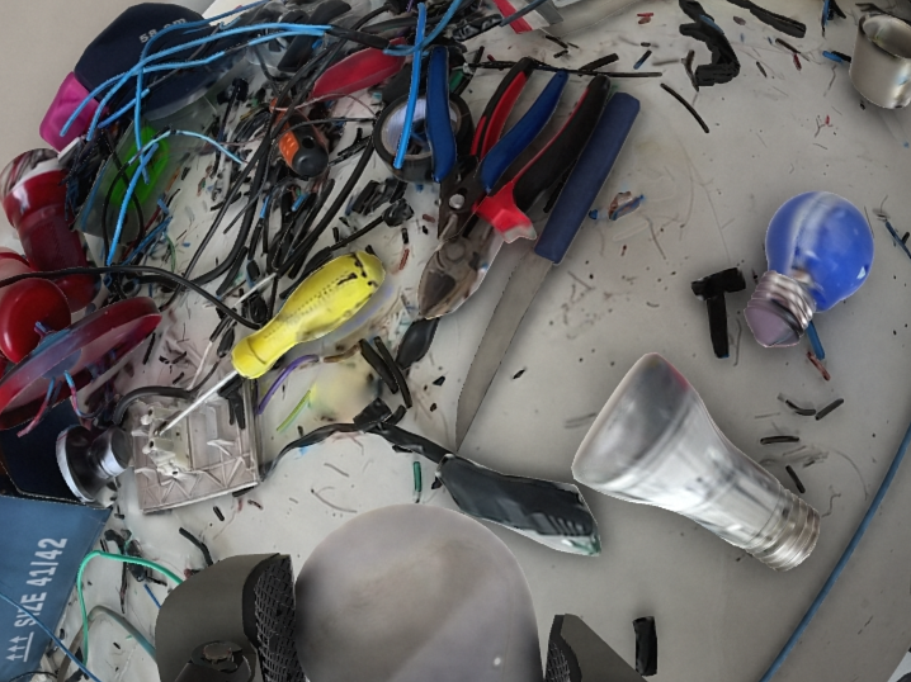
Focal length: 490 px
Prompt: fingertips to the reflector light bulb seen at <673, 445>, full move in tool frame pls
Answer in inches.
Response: Right by 3.0 in, up by 1.8 in, forward by 0.9 in

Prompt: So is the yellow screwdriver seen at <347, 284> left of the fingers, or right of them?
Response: Left

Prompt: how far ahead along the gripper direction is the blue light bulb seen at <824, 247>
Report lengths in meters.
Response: 0.023 m

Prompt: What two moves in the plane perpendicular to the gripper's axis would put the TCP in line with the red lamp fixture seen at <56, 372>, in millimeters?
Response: Left by 212 mm, up by 64 mm

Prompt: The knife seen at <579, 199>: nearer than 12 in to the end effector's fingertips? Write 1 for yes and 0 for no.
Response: 1

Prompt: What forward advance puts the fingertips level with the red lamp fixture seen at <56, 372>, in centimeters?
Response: 8.9 cm

